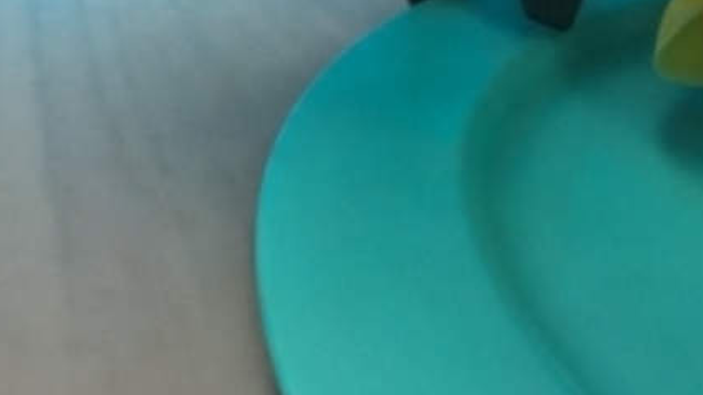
Q: I'd like the distance from the camera to the spot at pixel (290, 89). [mm]
A: 188 mm.
Q: From the camera, how far is the spot at pixel (37, 44)? [mm]
A: 213 mm.
Q: The spot at pixel (299, 150) — depth? [mm]
A: 137 mm.
Q: From the camera's point of view, which is nearer: the spot at pixel (127, 135) or the spot at pixel (497, 292)?
A: The spot at pixel (497, 292).
Q: Give the depth of the spot at pixel (382, 262) relative to the camera. [mm]
A: 114 mm.
Q: Now find how far the spot at pixel (127, 135) is from the spot at pixel (299, 150). [mm]
A: 52 mm.
